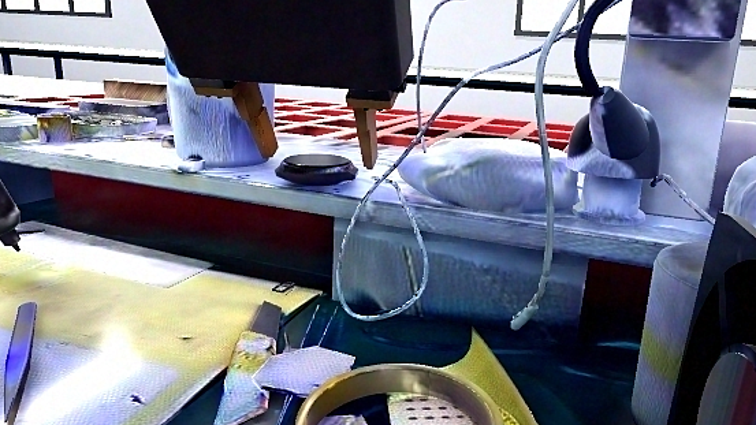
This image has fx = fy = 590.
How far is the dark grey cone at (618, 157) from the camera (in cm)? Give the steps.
Physical span ~ 5.0 cm
Endpoints: (569, 145), (660, 168)
Span in pixels = sqrt((660 - 569)**2 + (168 - 145)**2) = 94 px
Depth = focal length * physical span / span in pixels = 590 * 5.0 / 94 = 31.4 cm
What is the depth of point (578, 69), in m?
0.274
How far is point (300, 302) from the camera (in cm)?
38.7
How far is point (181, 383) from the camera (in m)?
0.292
